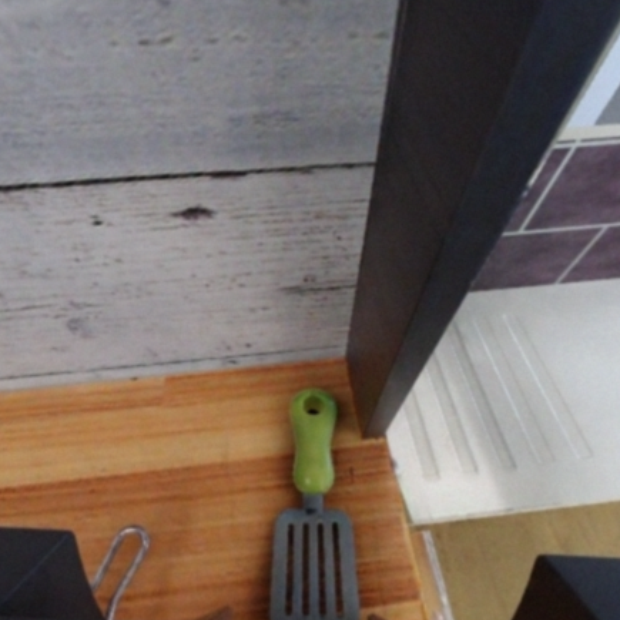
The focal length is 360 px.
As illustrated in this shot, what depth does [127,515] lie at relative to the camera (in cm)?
15.5

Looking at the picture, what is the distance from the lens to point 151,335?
16.3 centimetres

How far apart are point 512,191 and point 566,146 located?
0.126 meters

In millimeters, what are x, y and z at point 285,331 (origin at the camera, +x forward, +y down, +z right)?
(173, 11, -12)

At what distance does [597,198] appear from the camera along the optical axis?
0.180 m

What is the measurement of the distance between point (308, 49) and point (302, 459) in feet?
0.473

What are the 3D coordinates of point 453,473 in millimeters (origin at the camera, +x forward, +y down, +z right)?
(167, 77, 67)

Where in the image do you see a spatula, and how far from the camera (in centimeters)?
(307, 463), 15.3 centimeters

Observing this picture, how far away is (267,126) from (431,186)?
46 mm

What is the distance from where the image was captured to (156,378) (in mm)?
194

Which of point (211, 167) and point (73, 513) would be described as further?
point (73, 513)

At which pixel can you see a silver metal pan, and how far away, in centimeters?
(127, 529), 13.2 centimeters

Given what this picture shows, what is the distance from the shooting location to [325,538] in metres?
0.147

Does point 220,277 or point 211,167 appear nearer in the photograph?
point 211,167

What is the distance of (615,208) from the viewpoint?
0.187 m

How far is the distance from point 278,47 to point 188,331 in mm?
119

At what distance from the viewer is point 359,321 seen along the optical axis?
0.155 metres

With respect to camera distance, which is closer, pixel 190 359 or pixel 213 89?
pixel 213 89

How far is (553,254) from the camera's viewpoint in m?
0.211
